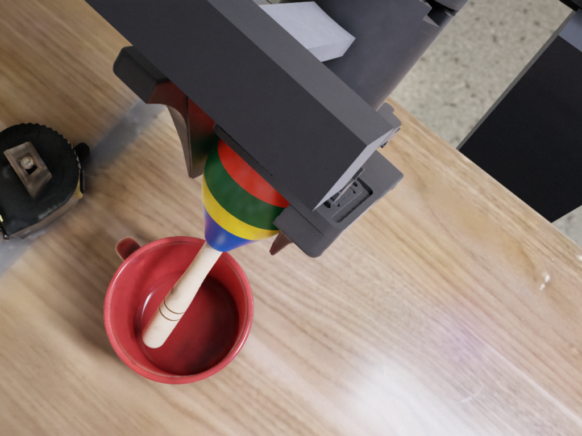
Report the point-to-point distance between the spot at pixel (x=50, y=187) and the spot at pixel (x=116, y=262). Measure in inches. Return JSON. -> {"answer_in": 2.7}
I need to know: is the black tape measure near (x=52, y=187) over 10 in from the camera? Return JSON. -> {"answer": true}
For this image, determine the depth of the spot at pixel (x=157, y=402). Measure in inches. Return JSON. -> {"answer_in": 18.6}
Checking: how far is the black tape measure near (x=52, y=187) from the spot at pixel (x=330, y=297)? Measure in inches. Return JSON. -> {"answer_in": 8.3}
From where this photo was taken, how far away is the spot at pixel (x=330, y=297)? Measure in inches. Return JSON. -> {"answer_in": 19.7}
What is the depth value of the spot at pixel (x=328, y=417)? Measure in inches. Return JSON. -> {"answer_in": 18.8}
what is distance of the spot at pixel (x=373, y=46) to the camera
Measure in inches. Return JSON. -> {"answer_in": 9.6}
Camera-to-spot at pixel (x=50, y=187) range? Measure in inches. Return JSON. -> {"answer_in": 18.7}
